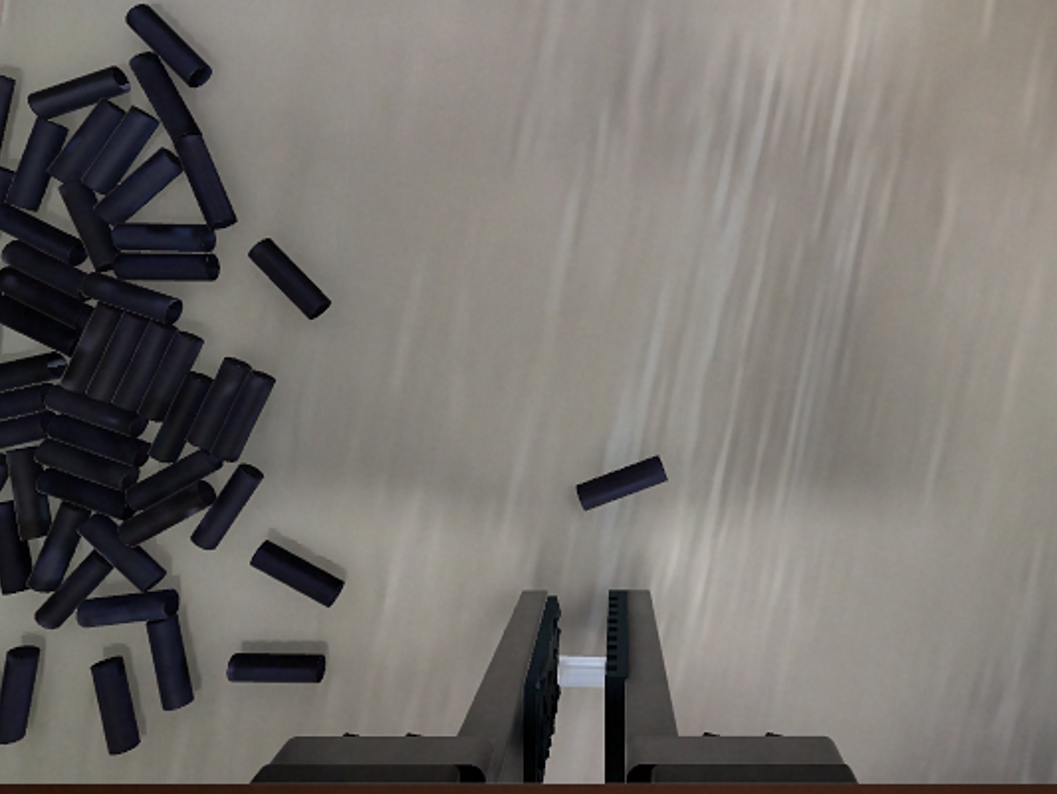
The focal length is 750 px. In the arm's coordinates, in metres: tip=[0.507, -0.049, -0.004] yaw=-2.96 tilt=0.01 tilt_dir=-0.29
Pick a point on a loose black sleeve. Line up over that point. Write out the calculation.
Loose black sleeve: pixel (306, 290)
Where the gripper would land: (589, 621)
Offset right in the picture ~ -0.063 m
Offset up in the picture ~ 0.077 m
Picture right, in the arm's axes = (cos(yaw), sin(yaw)) = (cos(-2.96), sin(-2.96)) = (-0.984, -0.181)
Picture up, in the arm's axes = (-sin(yaw), cos(yaw)) = (0.181, -0.984)
Move = offset right * picture right + offset up * picture up = -0.063 * (-0.984, -0.181) + 0.077 * (0.181, -0.984) = (0.076, -0.064) m
Target = tip + move = (0.507, -0.049) + (0.076, -0.064) = (0.583, -0.113) m
Distance to move = sqrt(0.076**2 + (-0.064)**2) = 0.099 m
Lined up before the move (within 0.02 m)? 0.099 >= 0.02, so no
